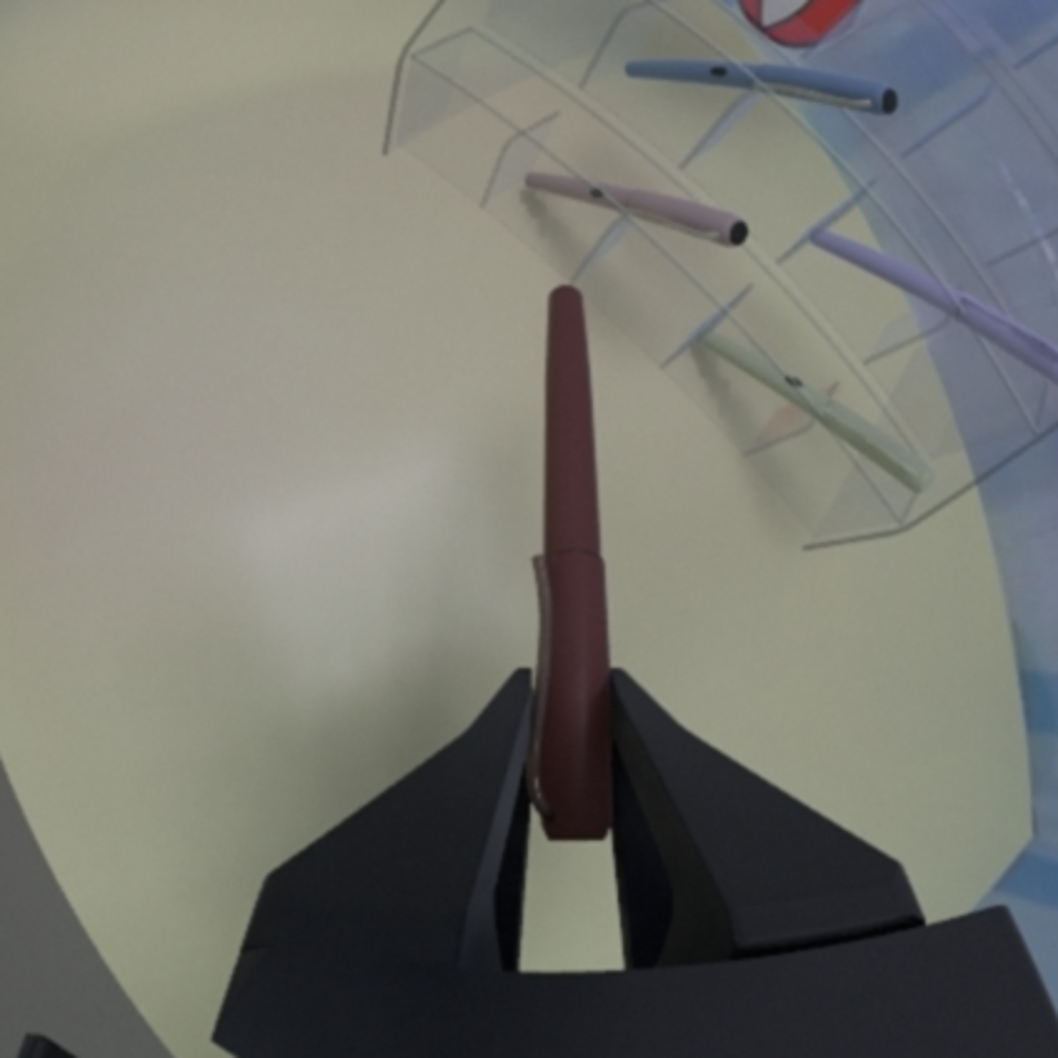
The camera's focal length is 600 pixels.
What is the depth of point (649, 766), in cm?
7.4
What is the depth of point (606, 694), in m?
0.11
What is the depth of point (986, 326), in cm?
17.6
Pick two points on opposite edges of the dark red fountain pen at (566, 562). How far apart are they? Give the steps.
Actual span ≈ 1.5 cm
Opposite edges: (533, 562), (604, 562)
Span in the image = 604 − 533 = 71 px
